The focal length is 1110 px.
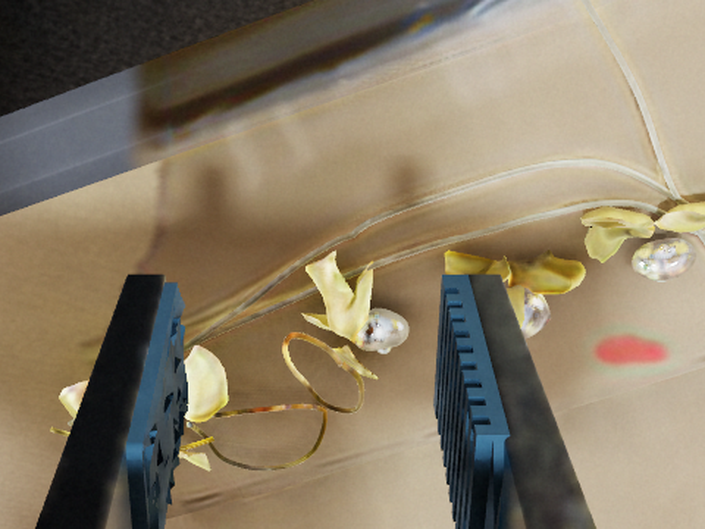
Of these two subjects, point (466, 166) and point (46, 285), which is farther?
point (46, 285)

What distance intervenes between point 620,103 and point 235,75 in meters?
0.10

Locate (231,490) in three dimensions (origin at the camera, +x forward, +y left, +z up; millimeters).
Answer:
(437, 48, -89)

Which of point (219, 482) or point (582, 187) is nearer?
point (582, 187)

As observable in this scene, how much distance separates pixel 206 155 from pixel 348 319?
74mm

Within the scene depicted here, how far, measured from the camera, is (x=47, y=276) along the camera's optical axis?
1.082ft

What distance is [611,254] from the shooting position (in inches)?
13.52

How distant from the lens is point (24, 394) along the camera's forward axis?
14.69 inches

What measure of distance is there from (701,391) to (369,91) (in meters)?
0.18

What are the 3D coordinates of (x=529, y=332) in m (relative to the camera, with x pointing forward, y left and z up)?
(0.334, -0.053, -0.020)

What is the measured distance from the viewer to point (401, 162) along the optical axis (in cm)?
30.7

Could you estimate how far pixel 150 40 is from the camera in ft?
0.92

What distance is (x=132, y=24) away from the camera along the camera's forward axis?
0.28m

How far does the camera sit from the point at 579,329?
375mm

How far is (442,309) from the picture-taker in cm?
16.7

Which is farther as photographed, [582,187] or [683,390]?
[683,390]

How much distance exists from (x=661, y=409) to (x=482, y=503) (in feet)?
0.91
